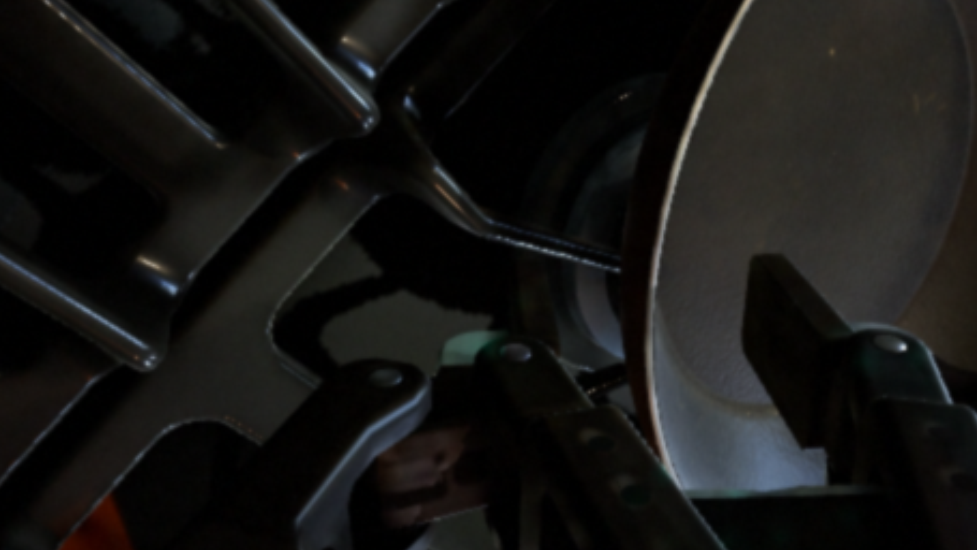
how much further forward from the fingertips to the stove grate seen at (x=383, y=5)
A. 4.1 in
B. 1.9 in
B
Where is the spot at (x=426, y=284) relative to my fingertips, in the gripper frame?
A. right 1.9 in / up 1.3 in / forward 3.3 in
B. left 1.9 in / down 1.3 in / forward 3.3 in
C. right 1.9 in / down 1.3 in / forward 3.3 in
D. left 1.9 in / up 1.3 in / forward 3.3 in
B
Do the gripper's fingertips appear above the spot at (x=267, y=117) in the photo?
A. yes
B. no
B
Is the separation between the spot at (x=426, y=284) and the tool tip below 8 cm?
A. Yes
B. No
B
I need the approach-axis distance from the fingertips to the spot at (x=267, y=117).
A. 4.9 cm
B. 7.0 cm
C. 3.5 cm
C
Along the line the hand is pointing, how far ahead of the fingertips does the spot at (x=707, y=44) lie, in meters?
0.011 m.
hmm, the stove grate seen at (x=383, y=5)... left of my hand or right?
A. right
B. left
B
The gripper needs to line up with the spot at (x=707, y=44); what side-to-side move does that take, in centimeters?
Right 1.2 cm.
